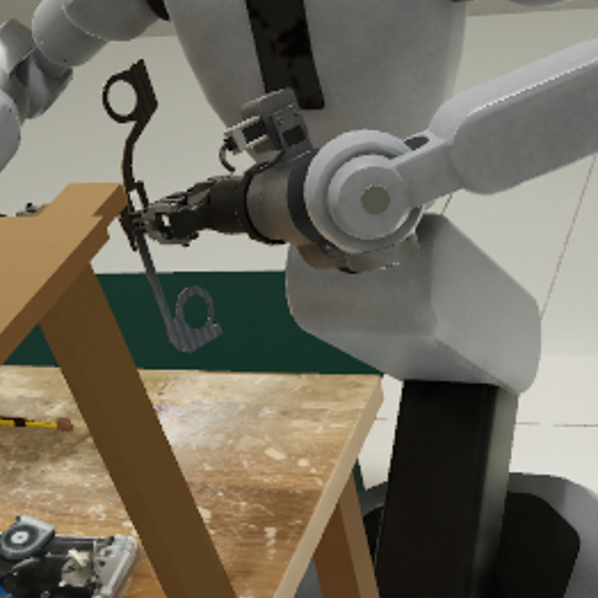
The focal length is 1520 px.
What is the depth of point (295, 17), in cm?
144.8
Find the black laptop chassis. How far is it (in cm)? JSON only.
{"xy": [58, 583], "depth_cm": 142.6}
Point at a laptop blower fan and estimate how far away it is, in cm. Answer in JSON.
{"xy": [21, 548], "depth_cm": 147.2}
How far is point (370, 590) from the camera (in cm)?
166.3
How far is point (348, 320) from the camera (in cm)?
169.4
